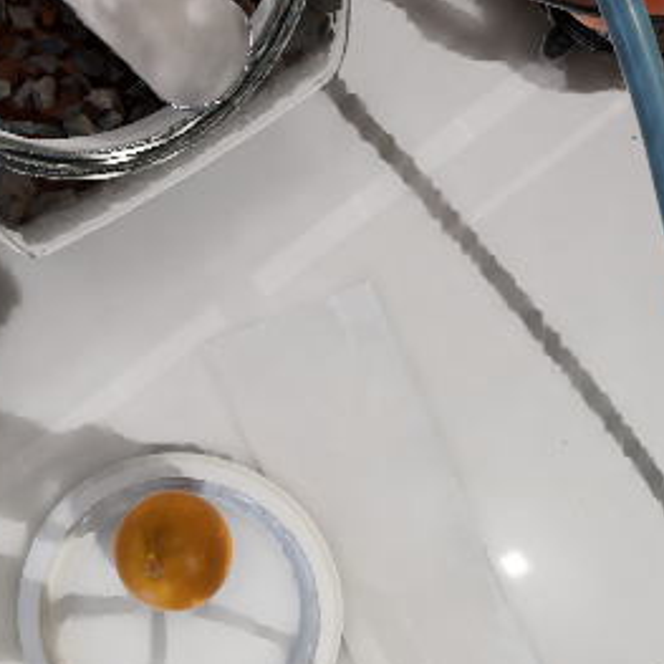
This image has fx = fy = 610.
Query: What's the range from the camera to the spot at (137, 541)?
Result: Around 225 mm
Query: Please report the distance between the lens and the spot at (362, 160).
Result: Around 306 mm
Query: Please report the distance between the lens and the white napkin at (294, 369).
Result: Around 287 mm
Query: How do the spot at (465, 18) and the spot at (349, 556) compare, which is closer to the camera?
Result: The spot at (349, 556)
